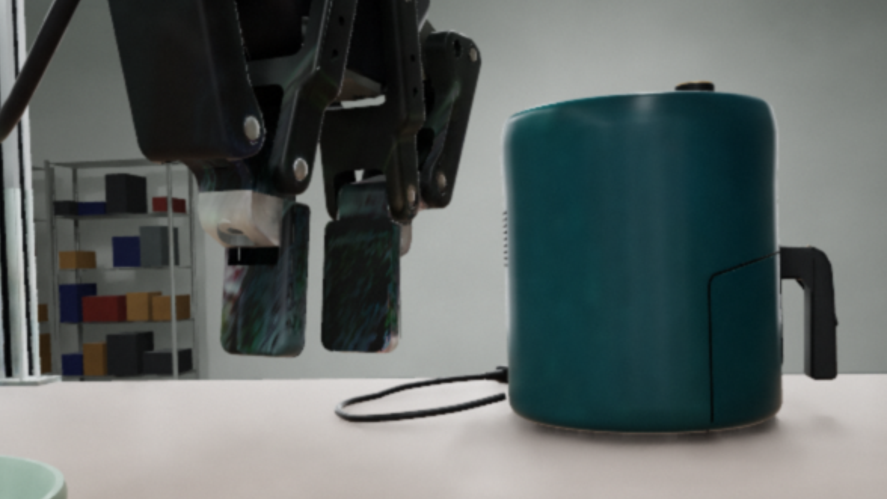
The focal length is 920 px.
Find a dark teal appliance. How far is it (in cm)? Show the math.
Position in the image: (641, 314)
Opposite edges: (663, 92), (676, 434)
Size in the image = √((676 - 663)² + (434 - 92)²) = 342 px
True size ≈ 25.1 cm
Distance from the camera = focal length · true size / size in the image = 920 · 25.1 / 342 = 67.5 cm
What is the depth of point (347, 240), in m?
0.27
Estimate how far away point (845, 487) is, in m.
0.53
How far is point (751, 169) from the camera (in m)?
0.69
